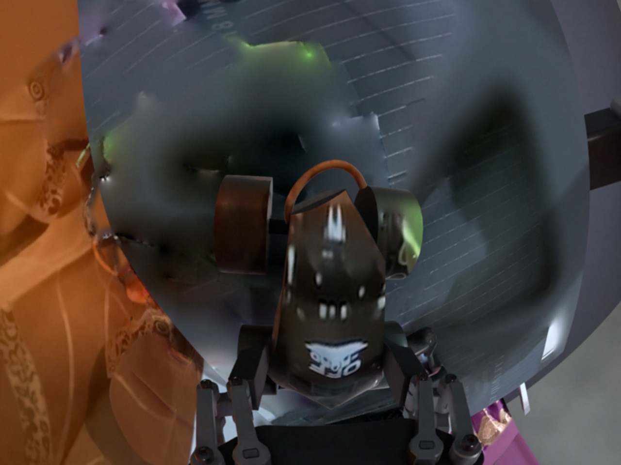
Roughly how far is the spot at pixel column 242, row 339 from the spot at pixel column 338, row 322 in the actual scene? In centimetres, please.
The distance is about 10.0 cm.
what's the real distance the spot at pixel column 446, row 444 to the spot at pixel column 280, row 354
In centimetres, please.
My estimate is 9.5 cm.
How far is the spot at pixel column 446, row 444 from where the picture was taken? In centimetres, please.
Looks like 6.2 cm.
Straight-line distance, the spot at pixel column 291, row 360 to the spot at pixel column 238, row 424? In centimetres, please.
6.5 cm
